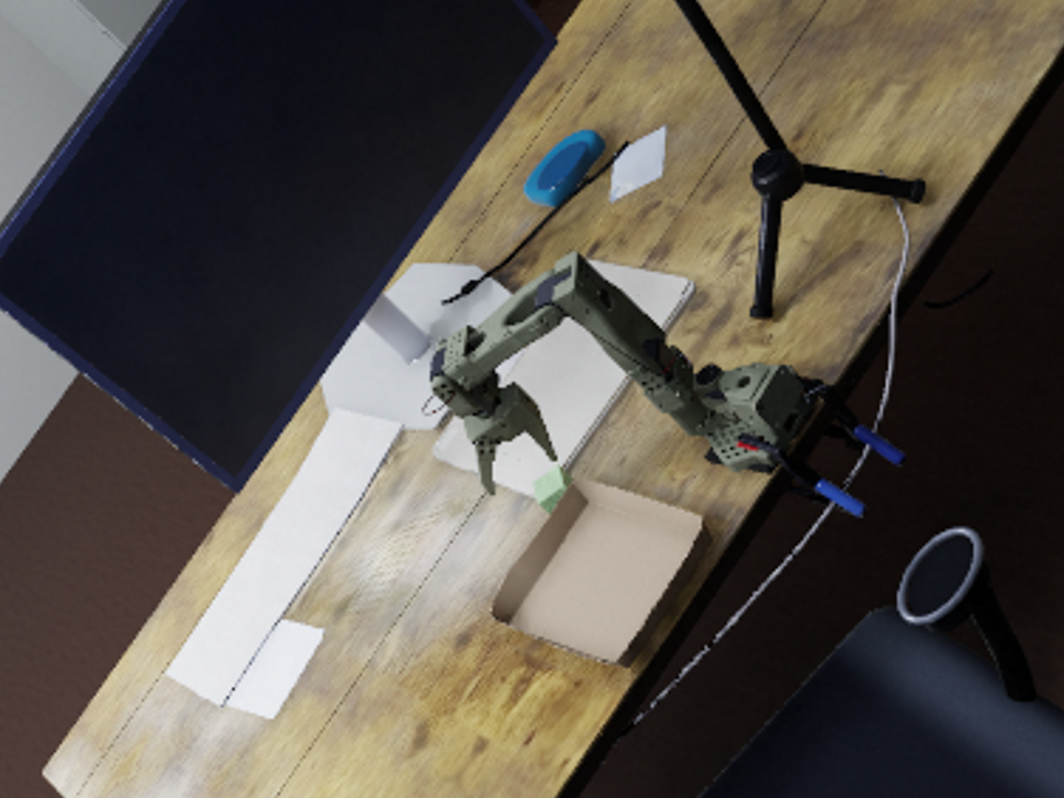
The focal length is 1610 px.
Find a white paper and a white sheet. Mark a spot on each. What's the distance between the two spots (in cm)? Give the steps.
White paper: pixel (258, 697), depth ≈ 183.9 cm
White sheet: pixel (281, 564), depth ≈ 194.5 cm
Gap in the image plane ≈ 15.7 cm
Depth gap = 194.5 − 183.9 = 10.6 cm
Total distance = √(gap in the image plane² + depth gap²) = √(15.7² + 10.6²) = 18.9 cm
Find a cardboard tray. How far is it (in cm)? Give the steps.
Pixel: (595, 601)
Edges: (555, 647), (644, 498)
Size in the image = √((644 − 555)² + (647 − 498)²) = 174 px
True size ≈ 16.6 cm
Distance from the camera = focal length × true size / size in the image = 1610 × 16.6 / 174 = 153.6 cm
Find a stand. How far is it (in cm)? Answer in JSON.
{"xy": [776, 162], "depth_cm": 151.5}
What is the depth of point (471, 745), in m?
1.557
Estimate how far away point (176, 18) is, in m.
1.603
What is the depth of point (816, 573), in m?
2.175
